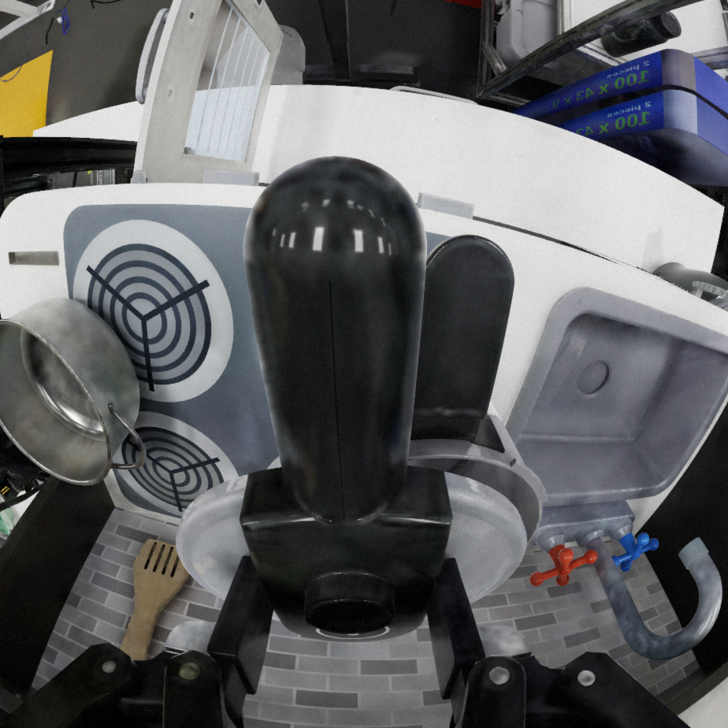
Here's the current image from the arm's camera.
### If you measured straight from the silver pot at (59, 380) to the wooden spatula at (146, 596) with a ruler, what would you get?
Approx. 177 mm.

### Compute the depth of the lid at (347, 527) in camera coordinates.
Approx. 73 mm.

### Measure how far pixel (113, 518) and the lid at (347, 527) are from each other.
Approx. 322 mm.

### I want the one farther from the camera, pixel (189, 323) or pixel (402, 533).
Pixel (189, 323).

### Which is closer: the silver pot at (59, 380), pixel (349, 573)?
Pixel (349, 573).

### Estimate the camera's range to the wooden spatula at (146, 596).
Approx. 202 mm.

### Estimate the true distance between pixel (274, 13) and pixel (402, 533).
Approx. 1817 mm.

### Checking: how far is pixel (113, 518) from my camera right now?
Approx. 264 mm.

